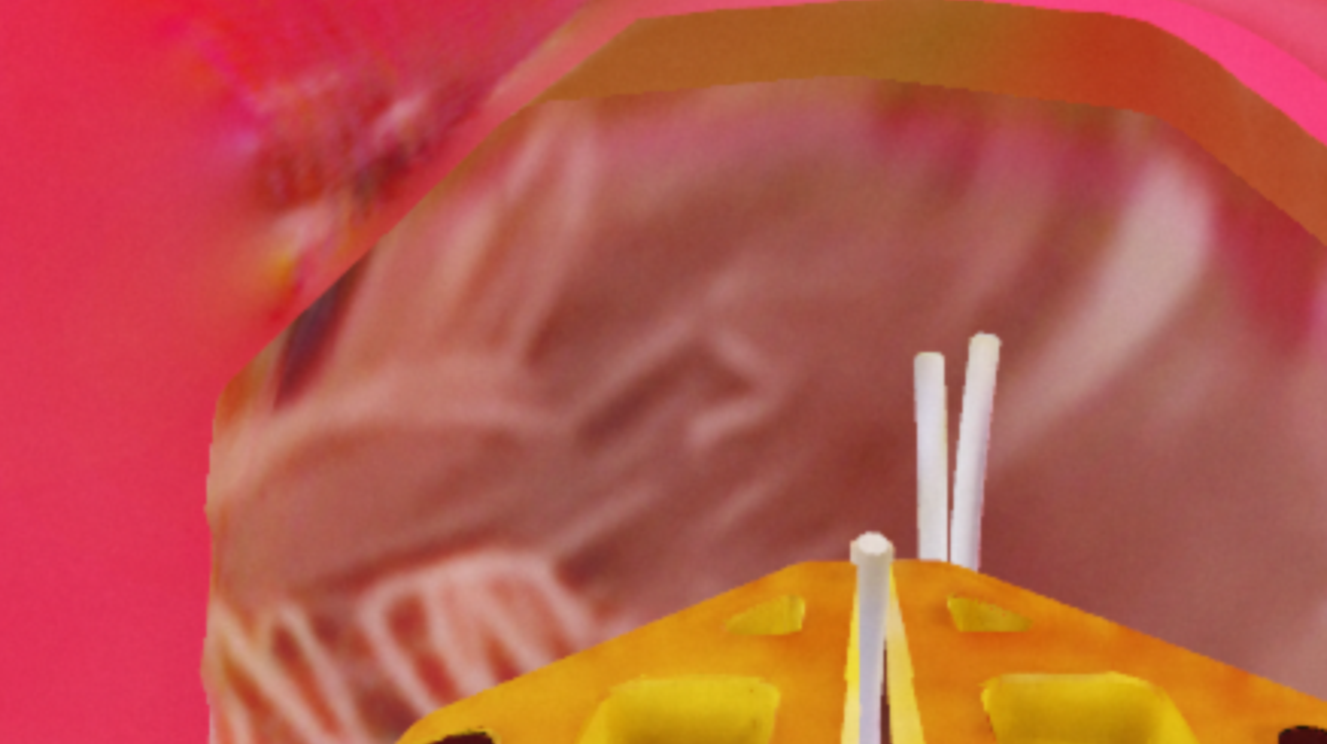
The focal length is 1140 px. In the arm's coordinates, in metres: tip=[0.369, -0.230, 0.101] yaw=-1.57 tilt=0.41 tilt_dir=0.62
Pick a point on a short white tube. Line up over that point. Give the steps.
Short white tube: at (927, 381)
Spot straight below the gripper: (960, 437)
Offset right in the picture ≈ -0.004 m
Offset up in the picture ≈ 0.008 m
Picture right, in the arm's axes = (cos(yaw), sin(yaw)) = (cos(-1.57), sin(-1.57)) = (0.001, -1.000)
Picture up, in the arm's axes = (-sin(yaw), cos(yaw)) = (1.000, 0.001)
Move = offset right × picture right + offset up × picture up = -0.004 × (0.001, -1.000) + 0.008 × (1.000, 0.001) = (0.008, 0.004) m
Target = tip + move = (0.369, -0.230) + (0.008, 0.004) = (0.377, -0.226) m
Length of the move = √(0.008² + 0.004²) = 0.009 m
Lined up before moving (within 0.02 m)? 0.009 < 0.02, so yes
